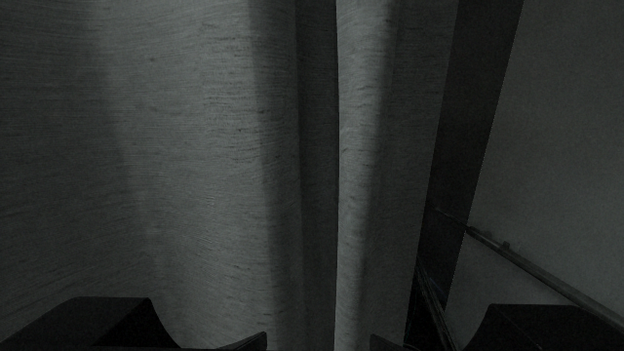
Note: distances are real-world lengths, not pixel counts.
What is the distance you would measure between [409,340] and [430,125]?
1584 mm

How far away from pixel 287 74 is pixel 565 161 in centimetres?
94.7

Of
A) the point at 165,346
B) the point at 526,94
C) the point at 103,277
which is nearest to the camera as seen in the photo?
the point at 165,346

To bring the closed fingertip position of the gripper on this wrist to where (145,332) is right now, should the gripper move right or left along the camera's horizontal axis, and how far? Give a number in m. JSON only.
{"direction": "left", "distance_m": 0.041}

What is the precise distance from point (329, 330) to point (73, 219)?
39.2cm

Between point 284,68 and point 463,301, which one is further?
point 463,301

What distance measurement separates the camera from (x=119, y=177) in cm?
21.2

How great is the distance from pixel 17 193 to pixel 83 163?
0.049 metres

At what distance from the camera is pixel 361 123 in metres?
0.155

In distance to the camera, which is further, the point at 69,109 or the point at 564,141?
the point at 564,141

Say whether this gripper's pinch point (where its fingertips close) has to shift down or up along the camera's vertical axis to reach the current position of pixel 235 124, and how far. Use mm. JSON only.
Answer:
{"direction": "up", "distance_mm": 147}

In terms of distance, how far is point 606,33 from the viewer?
1.758 feet

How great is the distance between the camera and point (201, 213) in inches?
8.08

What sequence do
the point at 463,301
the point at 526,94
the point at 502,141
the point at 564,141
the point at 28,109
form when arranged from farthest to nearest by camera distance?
the point at 463,301
the point at 502,141
the point at 526,94
the point at 564,141
the point at 28,109

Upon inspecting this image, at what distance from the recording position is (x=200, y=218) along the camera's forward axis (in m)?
0.208

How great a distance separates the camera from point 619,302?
0.549 m

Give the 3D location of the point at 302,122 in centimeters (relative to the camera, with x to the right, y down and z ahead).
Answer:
(-1.1, -6.2, 23.4)

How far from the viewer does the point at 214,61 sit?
0.506 feet

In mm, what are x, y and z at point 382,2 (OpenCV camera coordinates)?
(46, -113, 130)

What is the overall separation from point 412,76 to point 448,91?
1025 mm

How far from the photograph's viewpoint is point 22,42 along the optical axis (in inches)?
6.34

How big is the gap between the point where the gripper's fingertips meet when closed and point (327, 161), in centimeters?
18.6

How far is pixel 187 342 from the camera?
0.287m

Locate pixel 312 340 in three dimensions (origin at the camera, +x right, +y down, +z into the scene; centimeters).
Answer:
(0.1, 27.9, 33.8)

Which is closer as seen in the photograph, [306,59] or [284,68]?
[284,68]

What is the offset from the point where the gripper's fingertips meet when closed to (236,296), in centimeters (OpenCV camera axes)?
(-8.7, 2.8, 9.2)

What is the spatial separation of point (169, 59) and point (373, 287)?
0.426 metres
